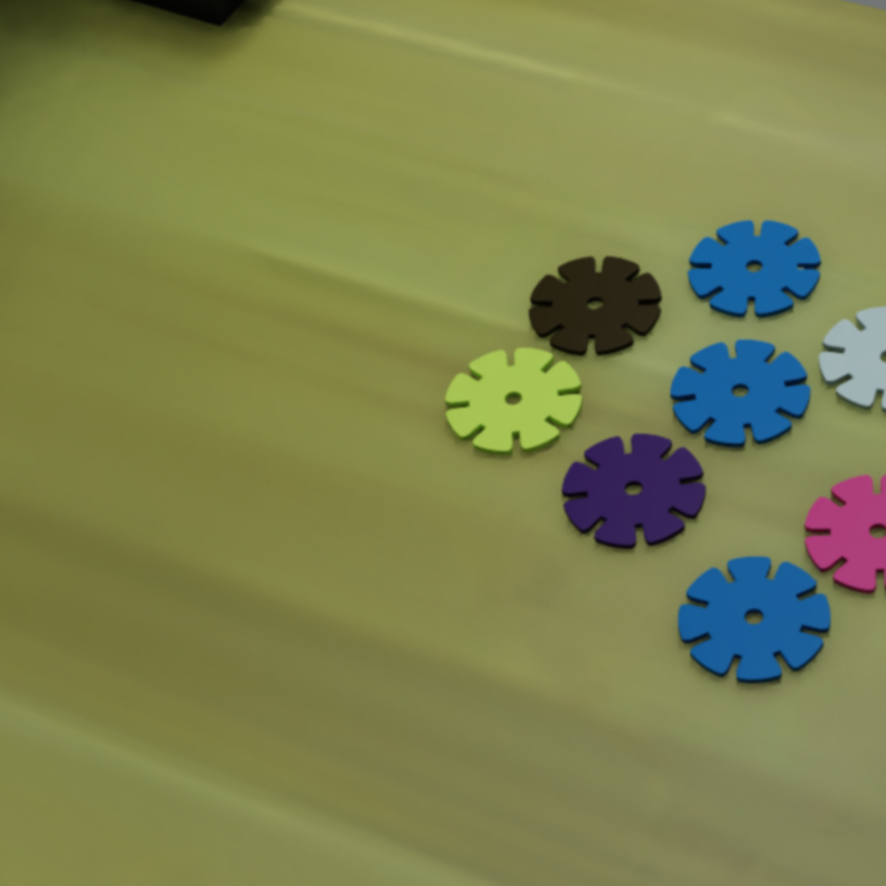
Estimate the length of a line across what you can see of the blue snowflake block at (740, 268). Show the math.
Real size ≈ 2.8 cm
Opposite edges: (691, 268), (805, 268)
Size in pixels = 805 − 691 = 114 px
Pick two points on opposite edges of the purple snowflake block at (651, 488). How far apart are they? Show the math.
Real size ≈ 2.7 cm
Opposite edges: (584, 497), (702, 482)
Size in pixels = √((702 − 584)² + (497 − 482)²) = 119 px
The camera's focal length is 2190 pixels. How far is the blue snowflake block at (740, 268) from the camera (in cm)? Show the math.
Depth = focal length × real size / size in pixels = 2190 × 2.8 / 114 = 53.8 cm
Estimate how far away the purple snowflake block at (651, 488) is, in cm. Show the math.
Depth = focal length × real size / size in pixels = 2190 × 2.7 / 119 = 49.7 cm
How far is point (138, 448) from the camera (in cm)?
52.7
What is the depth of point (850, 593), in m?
0.480
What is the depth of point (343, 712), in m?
0.472
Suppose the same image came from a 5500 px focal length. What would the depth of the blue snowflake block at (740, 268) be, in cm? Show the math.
Depth = focal length × real size / size in pixels = 5500 × 2.8 / 114 = 135.1 cm
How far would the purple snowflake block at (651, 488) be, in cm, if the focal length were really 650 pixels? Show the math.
Depth = focal length × real size / size in pixels = 650 × 2.7 / 119 = 14.7 cm
